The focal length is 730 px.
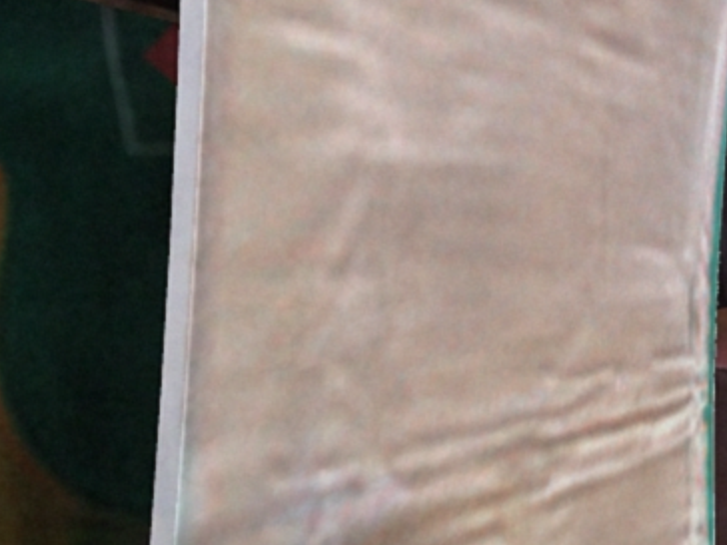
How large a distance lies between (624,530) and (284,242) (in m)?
0.11

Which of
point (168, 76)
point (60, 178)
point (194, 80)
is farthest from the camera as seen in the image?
point (168, 76)

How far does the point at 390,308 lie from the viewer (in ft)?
0.35

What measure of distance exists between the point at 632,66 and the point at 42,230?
0.20 metres

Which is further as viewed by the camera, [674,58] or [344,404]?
[674,58]

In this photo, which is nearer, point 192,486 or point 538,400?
point 192,486

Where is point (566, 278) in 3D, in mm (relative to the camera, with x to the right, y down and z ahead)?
(39, 1, 136)

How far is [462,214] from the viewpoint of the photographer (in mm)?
116

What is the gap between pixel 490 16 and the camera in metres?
0.11

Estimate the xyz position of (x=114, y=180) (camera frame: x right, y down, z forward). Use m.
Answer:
(-0.085, -0.032, 0.270)

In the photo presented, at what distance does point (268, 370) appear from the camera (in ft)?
0.32

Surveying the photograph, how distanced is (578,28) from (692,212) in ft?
0.20

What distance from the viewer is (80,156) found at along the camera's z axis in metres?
0.27

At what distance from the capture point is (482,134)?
0.382 ft

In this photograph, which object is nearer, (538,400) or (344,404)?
(344,404)

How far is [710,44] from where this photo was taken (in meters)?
0.16

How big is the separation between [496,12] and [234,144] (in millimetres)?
51

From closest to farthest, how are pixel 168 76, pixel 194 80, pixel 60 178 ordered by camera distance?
pixel 194 80, pixel 60 178, pixel 168 76

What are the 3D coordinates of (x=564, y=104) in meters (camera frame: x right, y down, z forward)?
(0.036, -0.031, 0.129)

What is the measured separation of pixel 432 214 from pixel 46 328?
0.18m

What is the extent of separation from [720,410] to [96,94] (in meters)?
0.29

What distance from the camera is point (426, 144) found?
0.358 ft

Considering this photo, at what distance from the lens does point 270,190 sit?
93 millimetres
